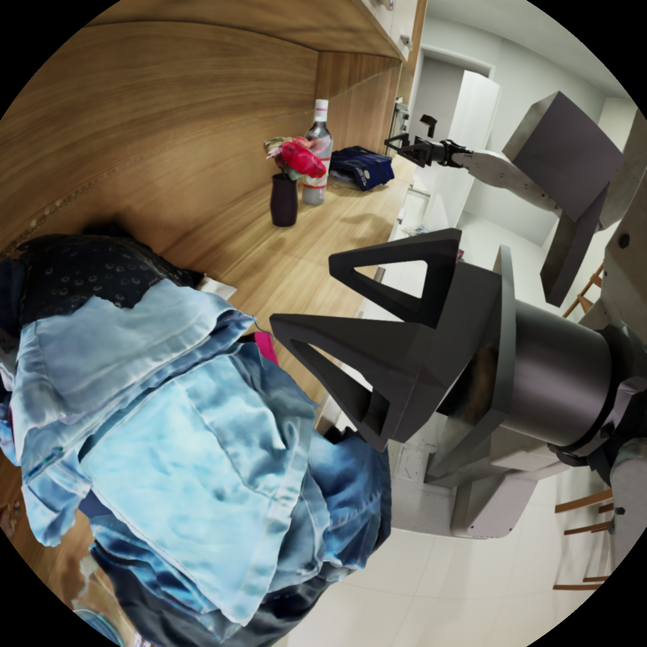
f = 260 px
From the light blue jeans at pixel [108, 369], how far is the navy shirt at pixel [368, 171], in cm? A rough figure will do.
85 cm
When you look at this photo, can you tell me which of the two, the black patterned garment at pixel [79, 275] or the light blue jeans at pixel [108, 369], is positioned farther away from the camera that took it?
the black patterned garment
Determine whether the navy shirt at pixel [368, 171] is positioned at a distance of less than 40 cm from the camera. Return a boolean.
false
In this image, which is closer: pixel [166, 501] or the cabinet door at pixel [399, 37]?
pixel [166, 501]
Between pixel [128, 164] and pixel [137, 281], what's closest to the camera?
pixel [137, 281]
Estimate depth: pixel [359, 181]. Report lengths in cm. A rough figure will do.
73 cm
Depth comparison between pixel [165, 312] and pixel [466, 394]: which is farther?
pixel [165, 312]
